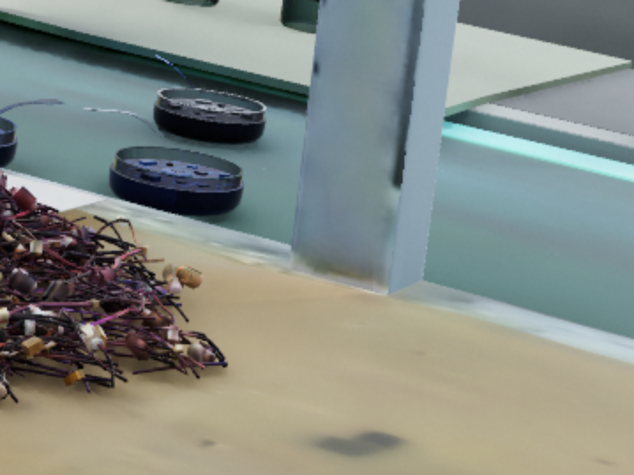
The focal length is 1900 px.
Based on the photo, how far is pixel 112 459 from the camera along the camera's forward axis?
0.54m

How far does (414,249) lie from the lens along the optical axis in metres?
0.79

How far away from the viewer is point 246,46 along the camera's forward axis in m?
1.35

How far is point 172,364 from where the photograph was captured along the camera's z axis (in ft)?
2.02

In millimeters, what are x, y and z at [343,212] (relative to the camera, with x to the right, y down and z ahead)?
(11, -10, 771)

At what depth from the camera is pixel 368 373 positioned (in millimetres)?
660

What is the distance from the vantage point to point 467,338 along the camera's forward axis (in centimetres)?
72.2

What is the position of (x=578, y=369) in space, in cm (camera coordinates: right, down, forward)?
(9.7, 4.9, 70.4)

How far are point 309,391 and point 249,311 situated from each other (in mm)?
86

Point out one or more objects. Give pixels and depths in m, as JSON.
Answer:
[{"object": "grey metal post", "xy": [361, 45], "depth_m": 0.755}]

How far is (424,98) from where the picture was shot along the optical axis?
76.1 cm

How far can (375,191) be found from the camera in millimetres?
763

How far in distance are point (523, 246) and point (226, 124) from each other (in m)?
0.21

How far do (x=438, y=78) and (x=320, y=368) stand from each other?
165mm
